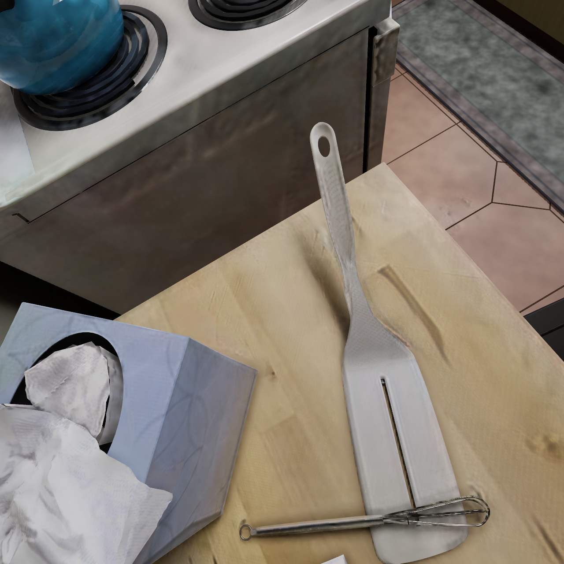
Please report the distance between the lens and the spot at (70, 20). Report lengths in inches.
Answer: 16.0
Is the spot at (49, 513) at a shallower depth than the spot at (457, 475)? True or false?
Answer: true
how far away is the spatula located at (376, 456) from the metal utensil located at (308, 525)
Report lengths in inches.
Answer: 2.6
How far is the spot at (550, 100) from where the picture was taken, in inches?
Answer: 54.5
